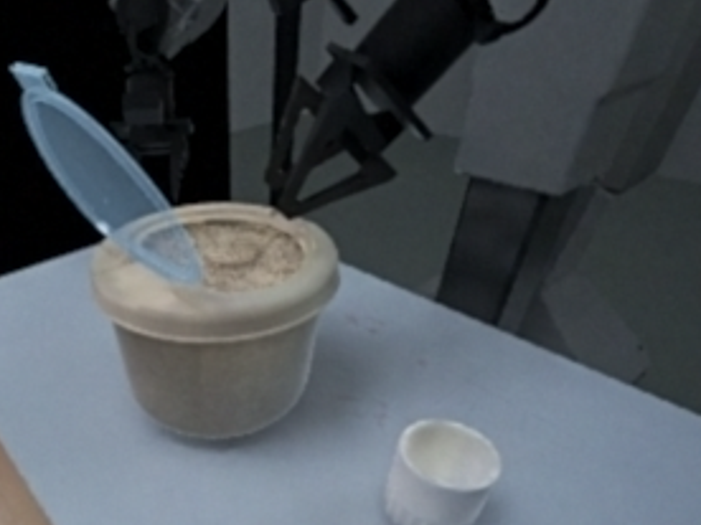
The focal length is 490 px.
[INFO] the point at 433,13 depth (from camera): 0.37 meters
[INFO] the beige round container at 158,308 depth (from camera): 0.31 meters
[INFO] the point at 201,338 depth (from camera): 0.32 meters
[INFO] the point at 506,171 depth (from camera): 0.87 meters
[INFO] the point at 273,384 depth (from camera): 0.38 meters
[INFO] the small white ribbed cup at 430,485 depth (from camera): 0.32 meters
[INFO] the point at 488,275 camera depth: 0.94 meters
